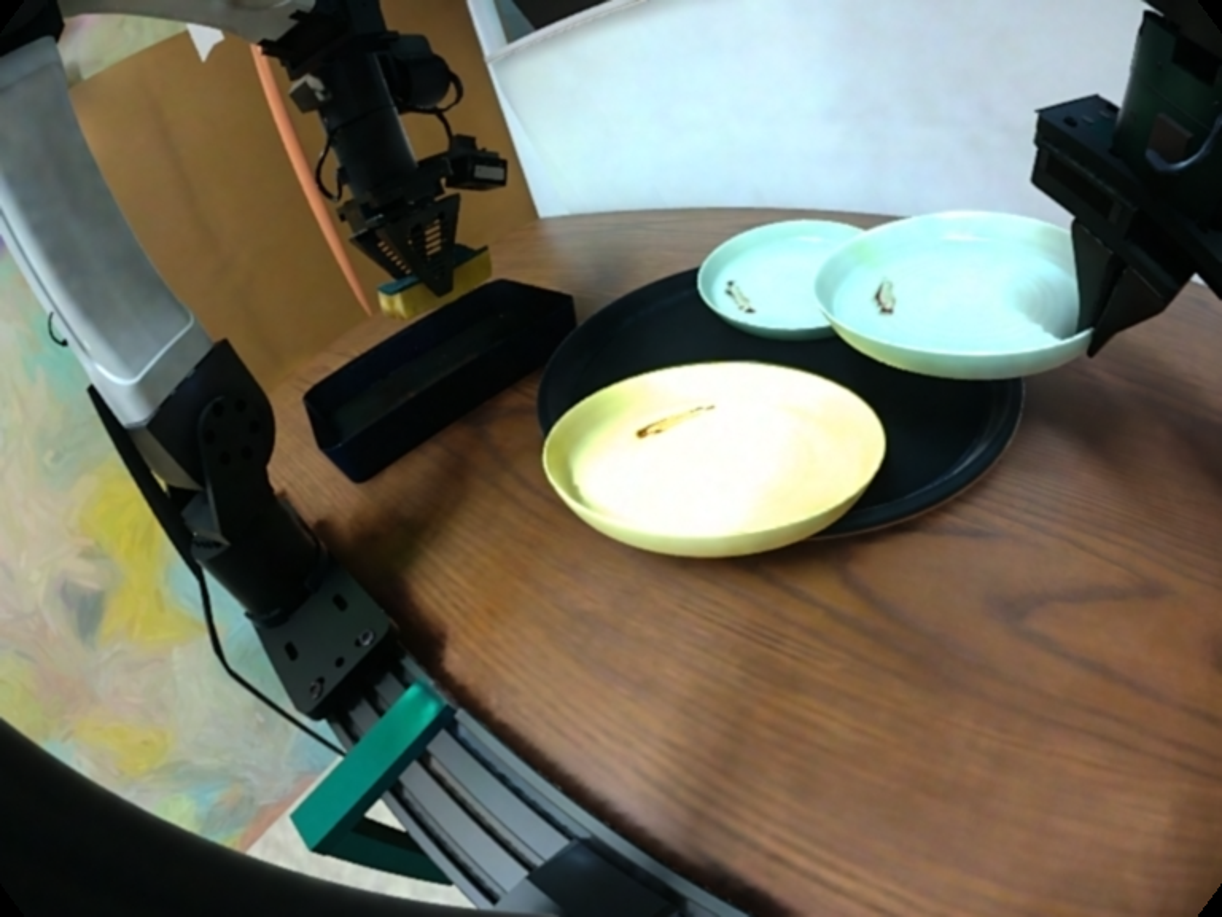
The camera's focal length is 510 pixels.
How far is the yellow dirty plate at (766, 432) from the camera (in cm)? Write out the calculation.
True span ≈ 18.1 cm
Edges: (544, 460), (881, 460)
Span in pixels = 881 − 544 = 337 px
Distance from the camera = focal length × true span ÷ span in pixels = 510 × 18.1 ÷ 337 = 27.4 cm
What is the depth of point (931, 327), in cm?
22.7
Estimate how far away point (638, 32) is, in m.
0.601
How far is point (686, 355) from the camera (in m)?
0.407
